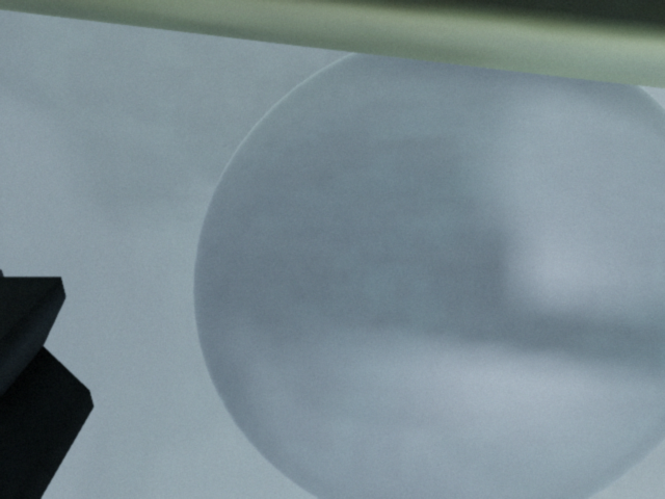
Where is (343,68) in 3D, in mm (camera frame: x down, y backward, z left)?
(-21, -61, -1)

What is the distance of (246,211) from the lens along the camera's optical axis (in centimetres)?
6.3

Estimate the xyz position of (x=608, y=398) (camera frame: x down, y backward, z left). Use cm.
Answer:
(1.9, -6.6, -3.4)

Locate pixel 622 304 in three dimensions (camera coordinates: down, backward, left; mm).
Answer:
(6, -62, -34)

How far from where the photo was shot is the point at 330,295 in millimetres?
64

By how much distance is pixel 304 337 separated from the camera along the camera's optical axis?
6.6 cm

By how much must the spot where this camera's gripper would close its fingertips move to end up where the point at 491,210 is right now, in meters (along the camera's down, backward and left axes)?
(-0.009, 0.024, -0.004)

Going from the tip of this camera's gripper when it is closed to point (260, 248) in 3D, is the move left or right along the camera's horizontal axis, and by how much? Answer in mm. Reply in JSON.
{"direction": "left", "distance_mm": 23}

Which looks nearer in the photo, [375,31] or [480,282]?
[375,31]

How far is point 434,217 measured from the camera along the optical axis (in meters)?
0.061

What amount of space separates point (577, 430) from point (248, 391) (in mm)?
42

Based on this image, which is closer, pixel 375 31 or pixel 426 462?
pixel 375 31

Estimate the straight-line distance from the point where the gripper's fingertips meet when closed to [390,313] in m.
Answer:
0.022

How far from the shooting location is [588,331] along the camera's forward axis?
0.063 meters

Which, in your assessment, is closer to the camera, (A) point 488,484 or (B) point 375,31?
(B) point 375,31

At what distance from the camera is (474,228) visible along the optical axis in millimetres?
61

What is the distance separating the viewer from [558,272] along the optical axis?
0.061 meters

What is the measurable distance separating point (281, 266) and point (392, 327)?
15 mm

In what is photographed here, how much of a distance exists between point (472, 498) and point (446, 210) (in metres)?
0.040

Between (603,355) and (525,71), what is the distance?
40mm

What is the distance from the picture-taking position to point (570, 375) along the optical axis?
6.5cm

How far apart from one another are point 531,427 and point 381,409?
0.019 m

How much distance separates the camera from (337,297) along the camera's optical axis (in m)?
0.064

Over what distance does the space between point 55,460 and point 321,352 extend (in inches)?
1.31

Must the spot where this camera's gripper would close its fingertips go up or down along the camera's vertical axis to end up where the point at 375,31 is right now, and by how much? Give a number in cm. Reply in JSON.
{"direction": "up", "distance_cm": 1.8}
